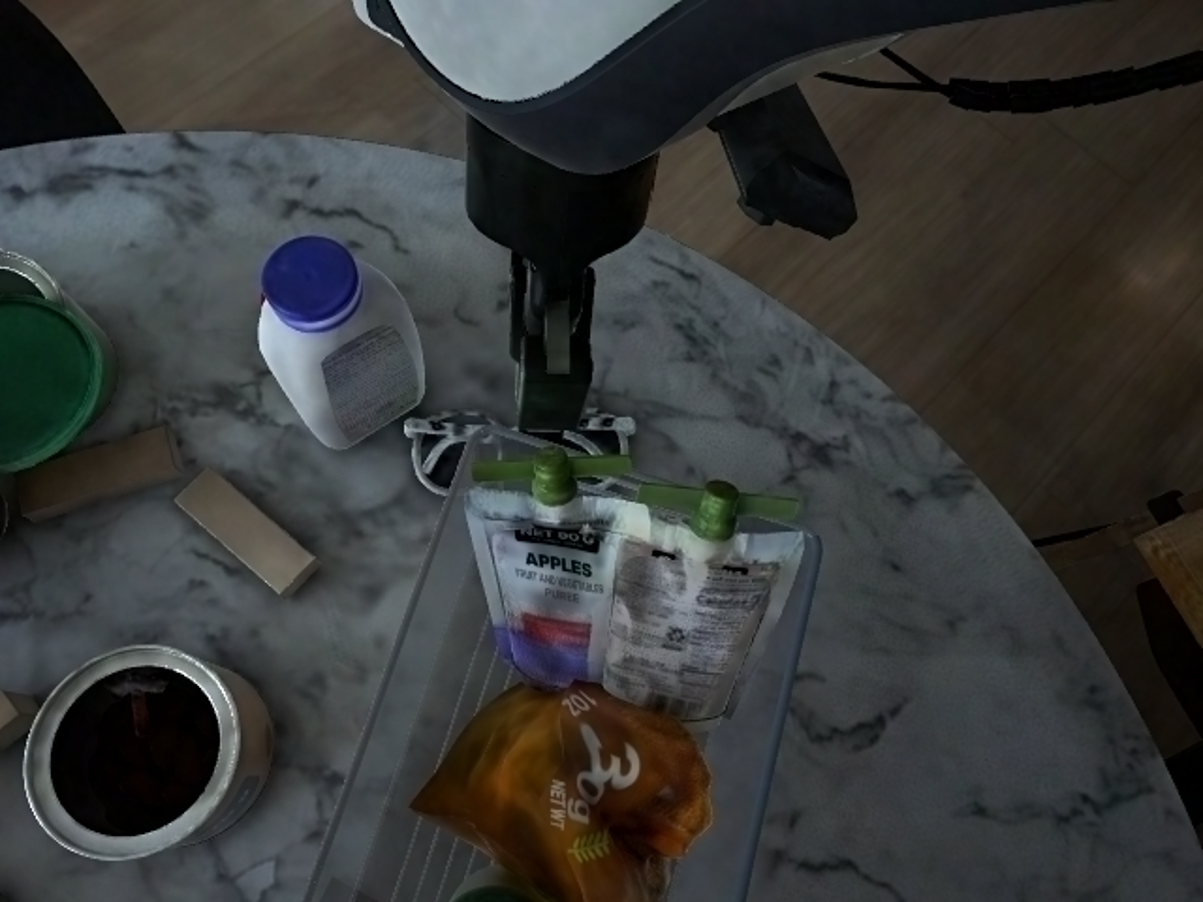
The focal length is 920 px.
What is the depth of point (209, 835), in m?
0.418
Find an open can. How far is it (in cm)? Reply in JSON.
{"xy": [187, 773], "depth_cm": 42.4}
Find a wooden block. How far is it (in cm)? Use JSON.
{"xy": [264, 553], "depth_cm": 46.3}
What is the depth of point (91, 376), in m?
0.430
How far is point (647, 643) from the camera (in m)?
0.401
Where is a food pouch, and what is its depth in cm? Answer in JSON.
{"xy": [705, 634], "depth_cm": 39.3}
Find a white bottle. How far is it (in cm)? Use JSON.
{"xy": [322, 382], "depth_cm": 41.6}
